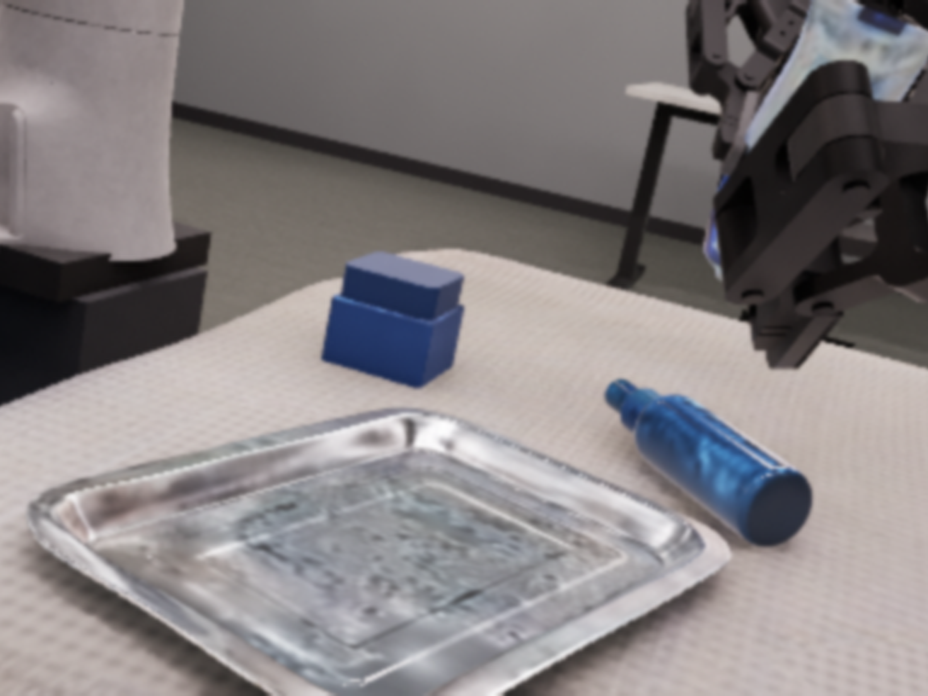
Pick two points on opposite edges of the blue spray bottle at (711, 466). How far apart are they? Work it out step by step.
Real size: about 4.0 cm
Endpoints: (691, 497), (736, 429)
Size in pixels = sqrt((736 - 691)^2 + (497 - 429)^2) = 82 px
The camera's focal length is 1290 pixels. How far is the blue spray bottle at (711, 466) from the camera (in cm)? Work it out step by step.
Depth = focal length * real size / size in pixels = 1290 * 4.0 / 82 = 62.9 cm
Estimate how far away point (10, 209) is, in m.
0.774
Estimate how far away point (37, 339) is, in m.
0.790
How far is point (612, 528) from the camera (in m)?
0.578
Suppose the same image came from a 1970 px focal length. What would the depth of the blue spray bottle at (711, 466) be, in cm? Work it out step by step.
Depth = focal length * real size / size in pixels = 1970 * 4.0 / 82 = 96.1 cm
